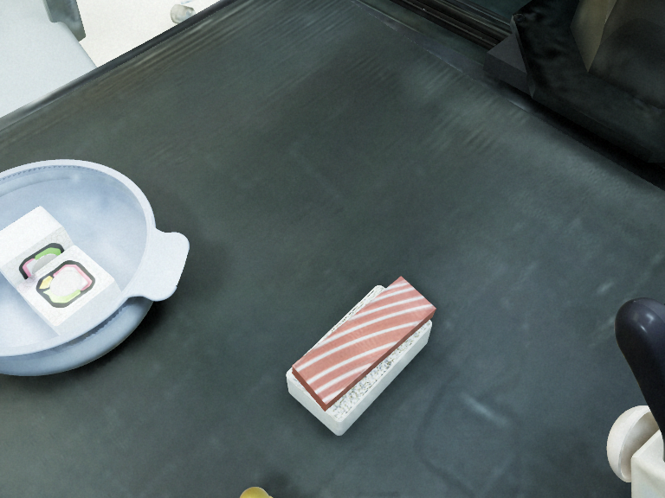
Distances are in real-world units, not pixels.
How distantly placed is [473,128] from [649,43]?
0.118m

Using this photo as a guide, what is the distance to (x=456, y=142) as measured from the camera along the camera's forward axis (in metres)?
0.416

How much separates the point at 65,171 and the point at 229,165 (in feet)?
0.346

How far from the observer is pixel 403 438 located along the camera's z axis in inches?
11.63

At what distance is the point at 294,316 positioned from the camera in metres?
0.336

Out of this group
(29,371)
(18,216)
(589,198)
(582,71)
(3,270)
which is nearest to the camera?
(29,371)

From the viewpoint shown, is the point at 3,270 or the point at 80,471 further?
the point at 3,270

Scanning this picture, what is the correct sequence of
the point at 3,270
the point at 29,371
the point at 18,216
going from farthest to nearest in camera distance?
the point at 18,216 > the point at 3,270 > the point at 29,371

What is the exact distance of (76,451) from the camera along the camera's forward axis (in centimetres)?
29.2

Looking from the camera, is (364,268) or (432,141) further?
(432,141)

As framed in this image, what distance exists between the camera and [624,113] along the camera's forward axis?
1.266ft

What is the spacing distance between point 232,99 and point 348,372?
24.7 cm

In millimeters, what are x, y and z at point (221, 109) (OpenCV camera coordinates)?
(-81, -102, 436)

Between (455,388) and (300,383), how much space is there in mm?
82

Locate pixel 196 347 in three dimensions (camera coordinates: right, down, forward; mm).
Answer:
(-73, 53, 325)

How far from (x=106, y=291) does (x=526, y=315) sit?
0.756 ft

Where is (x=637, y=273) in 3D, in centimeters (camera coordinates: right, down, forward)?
(17.9, 1.4, 35.2)

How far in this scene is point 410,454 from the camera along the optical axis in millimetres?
291

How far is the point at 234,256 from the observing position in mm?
360

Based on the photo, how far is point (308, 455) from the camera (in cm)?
29.1

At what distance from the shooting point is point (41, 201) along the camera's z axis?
0.352m

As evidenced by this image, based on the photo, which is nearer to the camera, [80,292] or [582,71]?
[80,292]

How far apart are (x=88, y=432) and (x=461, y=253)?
226mm
